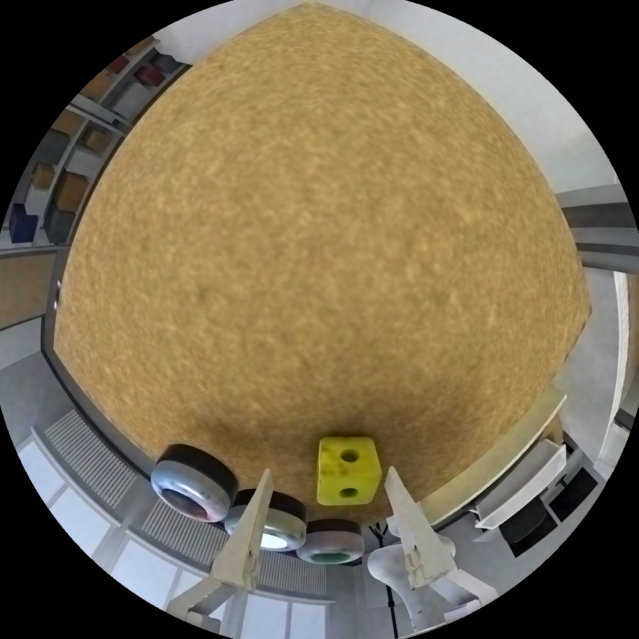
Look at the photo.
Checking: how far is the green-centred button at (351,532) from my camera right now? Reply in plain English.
From where the picture was taken, the green-centred button at (351,532) is about 15.2 cm away.
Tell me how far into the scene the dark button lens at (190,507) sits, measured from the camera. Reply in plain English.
The dark button lens at (190,507) has a depth from the camera of 10.9 cm.
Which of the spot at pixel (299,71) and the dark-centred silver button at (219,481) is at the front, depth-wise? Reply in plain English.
Of the spot at pixel (299,71) and the dark-centred silver button at (219,481), the shallower in depth is the spot at pixel (299,71).
